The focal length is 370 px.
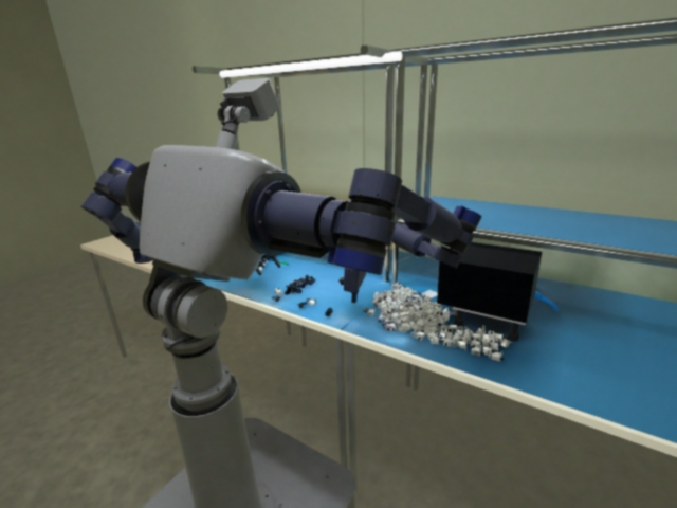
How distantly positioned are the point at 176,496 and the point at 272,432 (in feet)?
1.184

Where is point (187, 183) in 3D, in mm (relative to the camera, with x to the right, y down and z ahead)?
(-300, -140, 731)

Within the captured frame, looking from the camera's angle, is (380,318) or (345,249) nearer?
(345,249)

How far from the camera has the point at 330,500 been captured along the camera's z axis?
1.149 m

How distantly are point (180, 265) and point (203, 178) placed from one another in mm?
175

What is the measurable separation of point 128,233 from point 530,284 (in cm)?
121.8

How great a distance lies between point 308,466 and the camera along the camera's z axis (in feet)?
4.129

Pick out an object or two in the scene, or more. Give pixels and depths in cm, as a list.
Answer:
- black equipment (502, 296): 108.3 cm

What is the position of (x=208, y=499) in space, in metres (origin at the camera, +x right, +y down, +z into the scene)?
(-0.331, 0.626, 0.938)

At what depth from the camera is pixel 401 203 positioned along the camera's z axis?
0.643 m

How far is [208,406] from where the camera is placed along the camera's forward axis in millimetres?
860

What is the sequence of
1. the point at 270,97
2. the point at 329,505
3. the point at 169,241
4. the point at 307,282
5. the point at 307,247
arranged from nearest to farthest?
the point at 307,247
the point at 169,241
the point at 270,97
the point at 329,505
the point at 307,282

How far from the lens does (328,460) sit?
127.5 cm

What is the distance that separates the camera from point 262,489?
3.861ft

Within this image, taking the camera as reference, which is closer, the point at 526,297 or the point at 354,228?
the point at 354,228

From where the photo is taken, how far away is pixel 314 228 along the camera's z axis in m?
0.626

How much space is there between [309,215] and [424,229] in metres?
0.248

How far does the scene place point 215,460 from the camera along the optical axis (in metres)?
0.895
